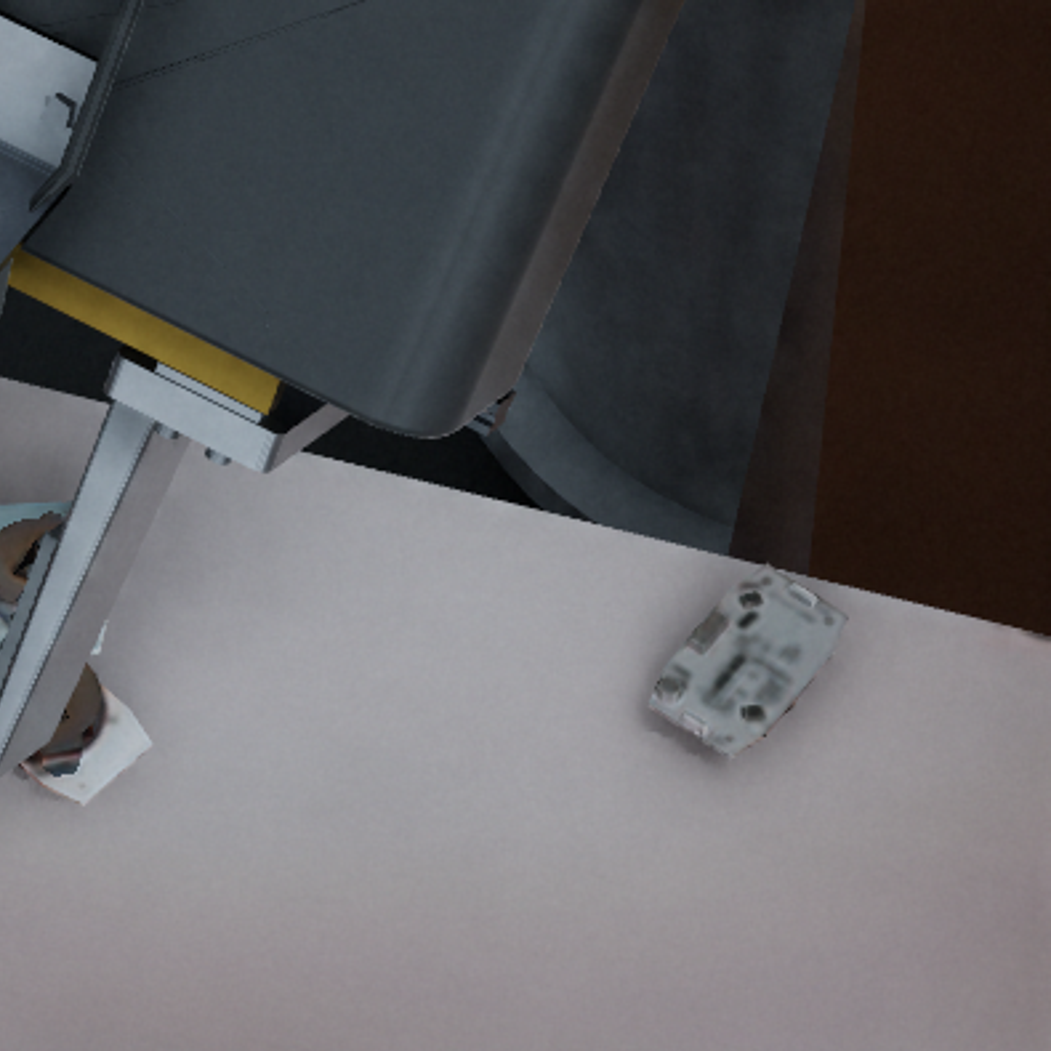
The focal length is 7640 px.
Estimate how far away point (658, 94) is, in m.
1.832
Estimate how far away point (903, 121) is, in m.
1.400
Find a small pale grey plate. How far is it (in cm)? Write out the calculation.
Pixel: (749, 655)
Edges: (700, 622), (796, 699)
Size in pixels = sqrt((796 - 700)^2 + (699 - 622)^2) = 123 px
Actual size: about 1.8 cm
Distance from the camera = focal length * actual size / size in pixels = 7640 * 1.8 / 123 = 111.8 cm
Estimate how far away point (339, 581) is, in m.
1.127
